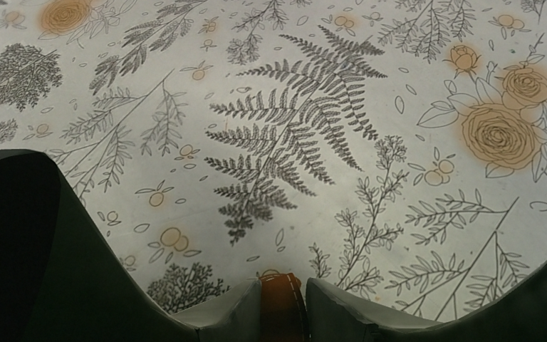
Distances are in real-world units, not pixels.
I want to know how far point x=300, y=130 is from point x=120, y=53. 14.3cm
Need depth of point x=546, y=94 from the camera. 18.2cm
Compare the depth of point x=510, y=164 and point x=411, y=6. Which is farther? point x=411, y=6
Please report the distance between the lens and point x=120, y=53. 21.6cm
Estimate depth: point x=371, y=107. 18.7cm
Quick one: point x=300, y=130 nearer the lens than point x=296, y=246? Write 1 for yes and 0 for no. 0
